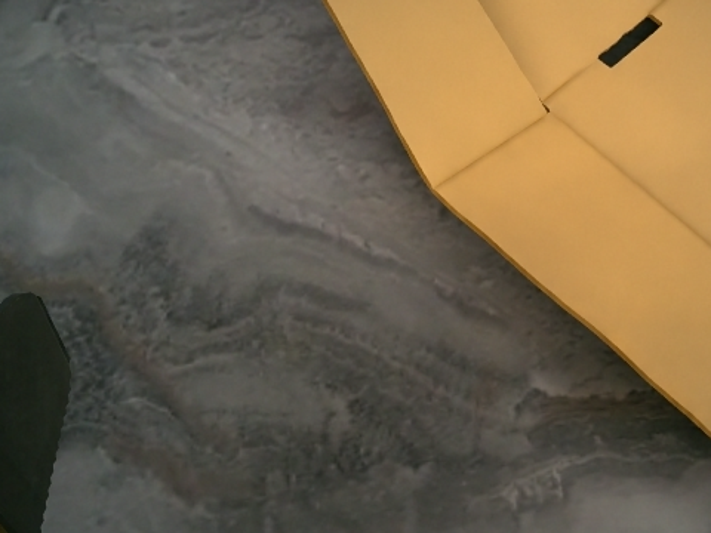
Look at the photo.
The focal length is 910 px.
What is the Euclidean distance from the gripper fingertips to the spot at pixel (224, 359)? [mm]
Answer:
About 95 millimeters.
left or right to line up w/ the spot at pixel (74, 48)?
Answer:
Left.
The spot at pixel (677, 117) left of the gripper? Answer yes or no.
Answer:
No.
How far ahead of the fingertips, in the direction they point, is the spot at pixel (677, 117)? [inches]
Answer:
About 3.6 inches.
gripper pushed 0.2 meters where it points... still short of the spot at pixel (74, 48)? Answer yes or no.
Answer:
No.
